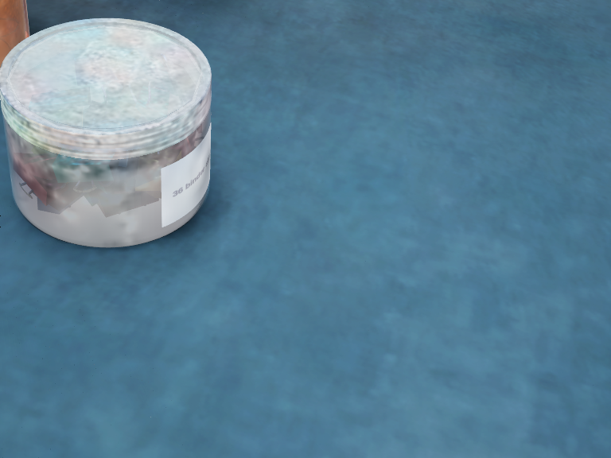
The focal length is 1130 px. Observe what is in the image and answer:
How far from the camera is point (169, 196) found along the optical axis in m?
0.539

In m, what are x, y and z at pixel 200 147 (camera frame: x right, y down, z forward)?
(-0.050, -0.039, 0.542)

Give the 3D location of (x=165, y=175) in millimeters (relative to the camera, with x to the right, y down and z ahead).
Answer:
(-65, -25, 529)

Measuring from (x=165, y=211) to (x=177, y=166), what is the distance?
25 millimetres

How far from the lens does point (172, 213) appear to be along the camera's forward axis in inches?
21.54

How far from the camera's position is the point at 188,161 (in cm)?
53.7

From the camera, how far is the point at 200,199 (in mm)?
565

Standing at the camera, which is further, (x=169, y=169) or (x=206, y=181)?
(x=206, y=181)

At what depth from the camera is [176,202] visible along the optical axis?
54.5cm

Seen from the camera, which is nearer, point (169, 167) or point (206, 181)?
point (169, 167)

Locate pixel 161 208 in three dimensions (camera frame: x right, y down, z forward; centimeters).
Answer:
(-6.8, -1.0, 54.0)

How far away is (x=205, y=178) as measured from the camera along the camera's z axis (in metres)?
0.564

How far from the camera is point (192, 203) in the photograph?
1.831ft

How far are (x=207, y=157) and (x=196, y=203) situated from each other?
24 mm

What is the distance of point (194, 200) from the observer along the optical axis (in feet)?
1.832

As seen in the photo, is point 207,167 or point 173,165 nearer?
point 173,165

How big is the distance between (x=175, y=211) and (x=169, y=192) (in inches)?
0.55

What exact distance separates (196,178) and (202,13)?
0.688ft

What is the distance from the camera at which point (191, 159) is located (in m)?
0.538
